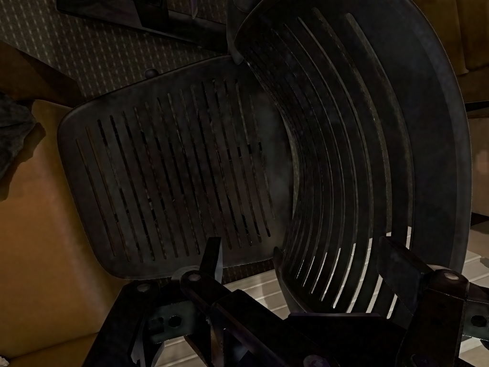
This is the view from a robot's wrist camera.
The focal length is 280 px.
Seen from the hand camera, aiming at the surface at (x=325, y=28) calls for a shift up.
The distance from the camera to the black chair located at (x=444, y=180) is 294 mm.
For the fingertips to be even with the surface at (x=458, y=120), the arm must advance 118 mm.
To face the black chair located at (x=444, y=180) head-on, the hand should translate 178 mm to the right and 6 mm up.
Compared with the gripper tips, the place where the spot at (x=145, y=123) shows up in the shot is higher.
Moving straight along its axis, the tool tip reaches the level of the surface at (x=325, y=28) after 180 mm.
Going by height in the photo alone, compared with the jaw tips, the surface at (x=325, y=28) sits higher.
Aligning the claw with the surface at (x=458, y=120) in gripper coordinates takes 173 mm to the right and 68 mm up.
